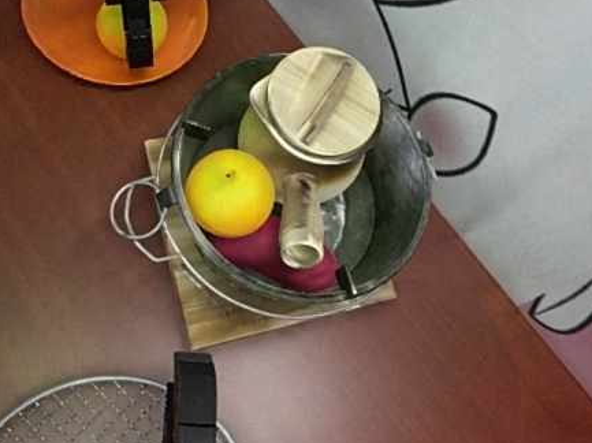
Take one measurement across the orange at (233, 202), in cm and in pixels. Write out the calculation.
Physical size ≈ 7.2 cm
Edges: (210, 154), (249, 233)
Size in pixels = sqrt((249 - 210)^2 + (233 - 154)^2) = 88 px
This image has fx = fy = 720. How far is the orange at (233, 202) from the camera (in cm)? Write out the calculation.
Distance = focal length * physical size / size in pixels = 720 * 7.2 / 88 = 58.9 cm
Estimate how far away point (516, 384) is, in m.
0.748
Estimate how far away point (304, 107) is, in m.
0.592
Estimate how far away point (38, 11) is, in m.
0.790
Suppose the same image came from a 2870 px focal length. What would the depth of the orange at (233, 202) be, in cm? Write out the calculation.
Distance = focal length * physical size / size in pixels = 2870 * 7.2 / 88 = 234.8 cm
